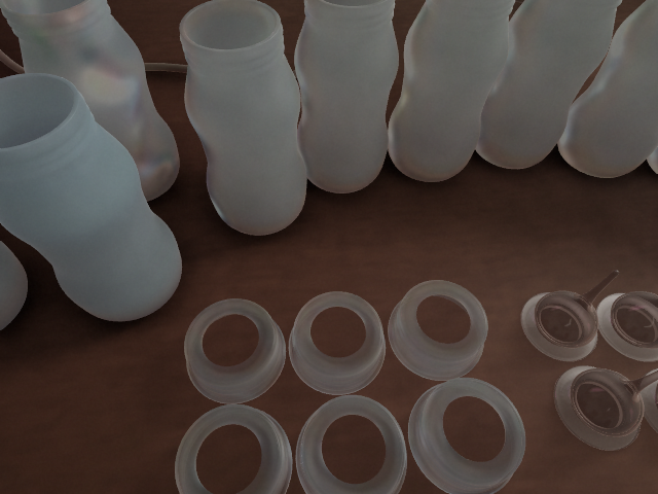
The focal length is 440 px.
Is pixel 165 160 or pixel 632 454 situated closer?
pixel 632 454

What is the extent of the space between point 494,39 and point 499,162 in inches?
3.42

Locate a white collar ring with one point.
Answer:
(433, 447)

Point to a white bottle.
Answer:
[467,35]

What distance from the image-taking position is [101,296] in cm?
18.3

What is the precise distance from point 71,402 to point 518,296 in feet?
0.691

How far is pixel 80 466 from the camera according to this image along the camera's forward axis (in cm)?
17.3

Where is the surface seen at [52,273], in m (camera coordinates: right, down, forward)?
(-0.140, 0.013, 0.222)

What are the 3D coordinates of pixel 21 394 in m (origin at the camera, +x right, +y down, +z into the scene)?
(-0.132, 0.063, 0.188)

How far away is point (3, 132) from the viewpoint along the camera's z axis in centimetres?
15.1

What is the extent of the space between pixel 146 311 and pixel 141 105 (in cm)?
9.8

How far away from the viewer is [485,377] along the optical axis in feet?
0.643

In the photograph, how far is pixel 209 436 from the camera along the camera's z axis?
0.591 feet

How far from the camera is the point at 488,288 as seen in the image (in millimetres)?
221

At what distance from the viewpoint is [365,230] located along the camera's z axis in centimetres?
24.0

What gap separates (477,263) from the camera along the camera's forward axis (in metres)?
0.229

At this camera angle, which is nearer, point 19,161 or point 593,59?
point 19,161

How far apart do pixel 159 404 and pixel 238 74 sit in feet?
0.454

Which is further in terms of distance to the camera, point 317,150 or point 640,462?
point 317,150
